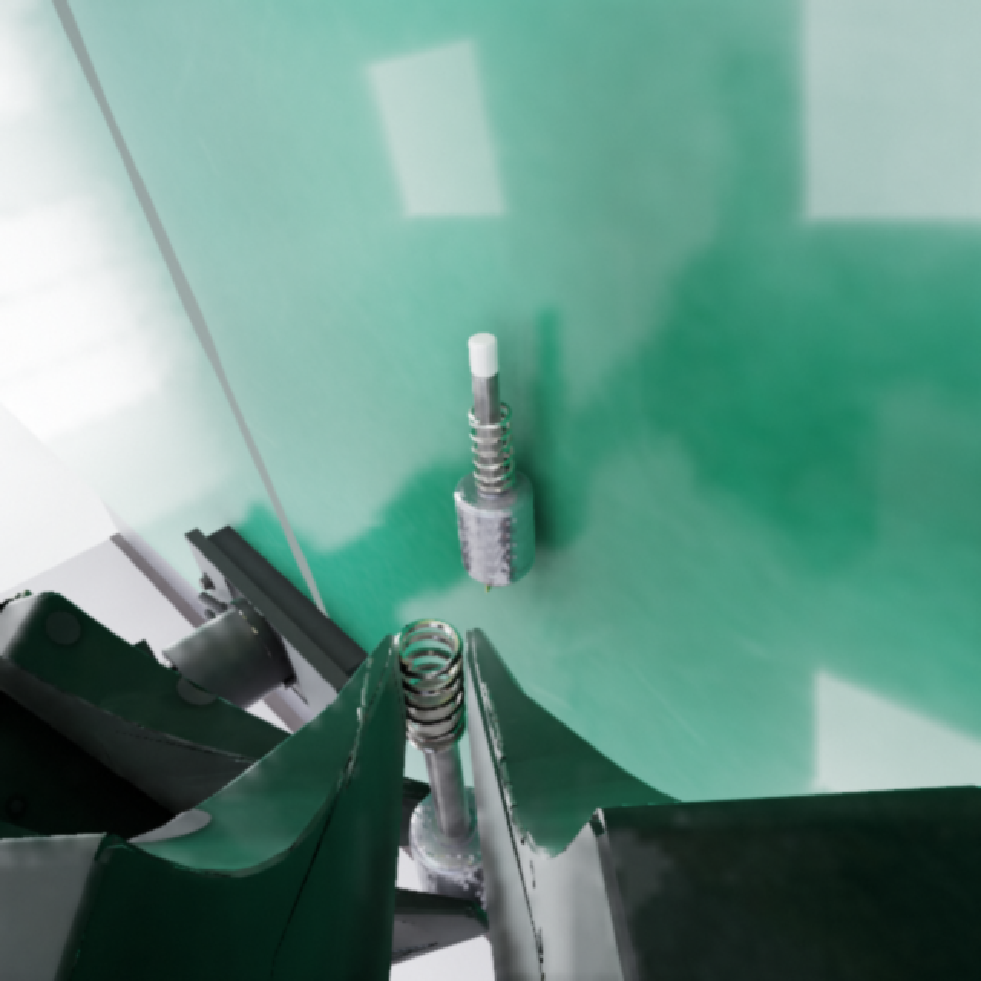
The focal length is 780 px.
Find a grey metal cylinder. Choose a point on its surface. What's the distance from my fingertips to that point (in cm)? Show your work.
Where the fingertips would meet: pixel (430, 624), depth ≈ 14.0 cm
Grey metal cylinder: pixel (489, 531), depth ≈ 22.9 cm
Forward = object depth - fingertip depth = 22.9 - 14.0 = 8.9 cm
Right of the fingertips ≈ 1.1 cm
Down from the fingertips ≈ -1.2 cm
Straight-line distance = sqrt(forward^2 + right^2 + down^2) = sqrt(8.9^2 + 1.1^2 + (-1.2)^2) = 9.0 cm
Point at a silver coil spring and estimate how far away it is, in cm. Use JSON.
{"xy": [428, 673], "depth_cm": 13.2}
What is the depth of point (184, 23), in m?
0.267
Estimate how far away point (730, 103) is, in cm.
13.4
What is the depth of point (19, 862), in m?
0.031
